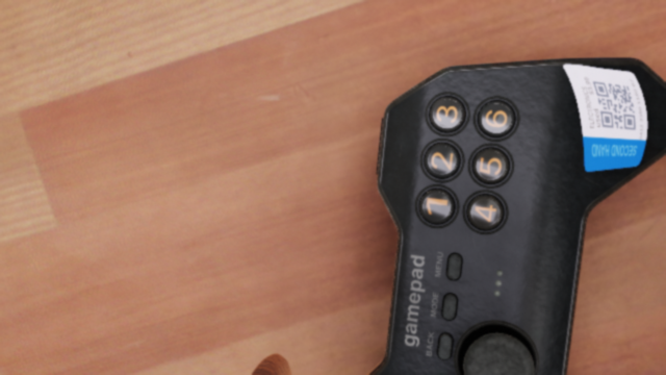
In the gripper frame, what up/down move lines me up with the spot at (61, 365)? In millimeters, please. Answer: down 26mm
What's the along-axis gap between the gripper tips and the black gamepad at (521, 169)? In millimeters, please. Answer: 59mm
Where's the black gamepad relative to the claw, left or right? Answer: right
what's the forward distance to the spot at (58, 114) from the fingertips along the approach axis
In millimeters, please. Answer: 104mm
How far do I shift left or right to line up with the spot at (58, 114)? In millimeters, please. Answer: left 139mm
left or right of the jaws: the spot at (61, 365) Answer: left
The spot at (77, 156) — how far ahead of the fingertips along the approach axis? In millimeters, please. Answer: 104mm
